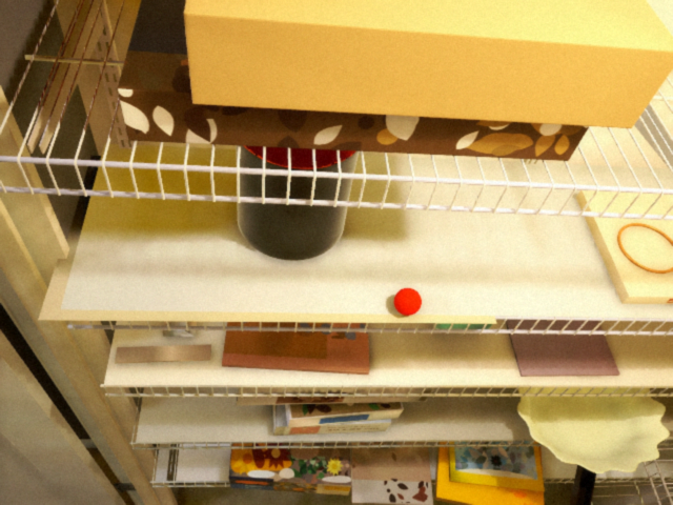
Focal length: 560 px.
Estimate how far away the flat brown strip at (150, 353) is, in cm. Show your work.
Actual size ≈ 16.1 cm
Opposite edges: (115, 355), (211, 352)
Size in the image = √((211 - 115)² + (355 - 352)²) = 96 px
Depth = focal length × actual size / size in the image = 560 × 16.1 / 96 = 93.9 cm
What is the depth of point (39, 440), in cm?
118.8
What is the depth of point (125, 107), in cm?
52.1
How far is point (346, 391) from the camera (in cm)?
113.7
